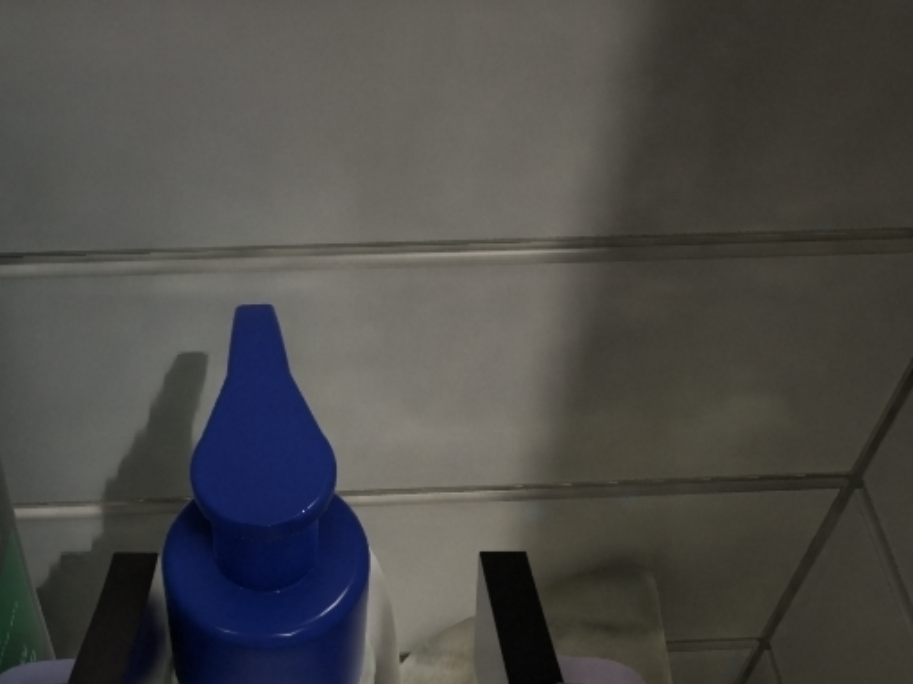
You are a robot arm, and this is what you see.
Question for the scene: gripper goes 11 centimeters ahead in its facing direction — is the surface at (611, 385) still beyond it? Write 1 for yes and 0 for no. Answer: 0
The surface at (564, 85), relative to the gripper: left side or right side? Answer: right
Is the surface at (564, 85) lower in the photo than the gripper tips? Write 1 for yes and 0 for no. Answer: 0
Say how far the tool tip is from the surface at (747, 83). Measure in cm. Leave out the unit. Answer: 10.5
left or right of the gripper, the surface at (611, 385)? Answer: right
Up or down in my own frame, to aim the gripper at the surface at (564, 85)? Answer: up
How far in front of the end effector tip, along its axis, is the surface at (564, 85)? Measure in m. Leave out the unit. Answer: 0.029
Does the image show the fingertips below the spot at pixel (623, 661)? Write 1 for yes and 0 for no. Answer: 0
